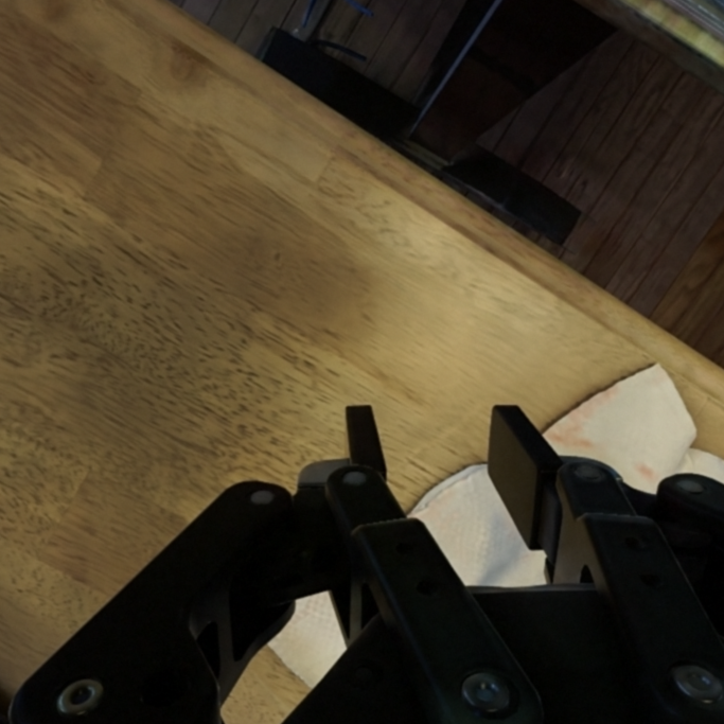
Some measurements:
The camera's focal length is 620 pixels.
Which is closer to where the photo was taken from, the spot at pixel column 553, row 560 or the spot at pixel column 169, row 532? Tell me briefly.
Should be the spot at pixel column 553, row 560.
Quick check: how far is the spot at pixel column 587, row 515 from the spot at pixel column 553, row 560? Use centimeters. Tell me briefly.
3.0 cm or so.
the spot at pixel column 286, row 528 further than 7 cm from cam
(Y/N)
Y
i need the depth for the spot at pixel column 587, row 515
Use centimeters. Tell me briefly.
Its depth is about 10.6 cm.
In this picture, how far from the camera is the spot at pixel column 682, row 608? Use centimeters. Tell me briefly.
The spot at pixel column 682, row 608 sits about 8.4 cm away.
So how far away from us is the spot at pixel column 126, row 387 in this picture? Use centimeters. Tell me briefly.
I'd say 34.2 cm.
